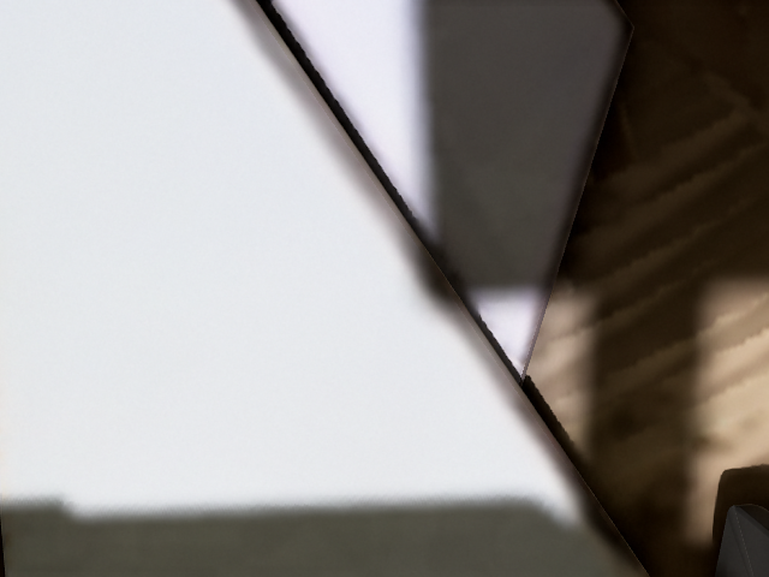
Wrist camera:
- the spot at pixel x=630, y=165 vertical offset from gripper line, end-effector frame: Up: 39 millimetres.
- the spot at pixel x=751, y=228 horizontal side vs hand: Right.
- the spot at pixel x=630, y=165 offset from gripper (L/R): Right: 33 millimetres.
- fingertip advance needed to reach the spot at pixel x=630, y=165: 20 millimetres.
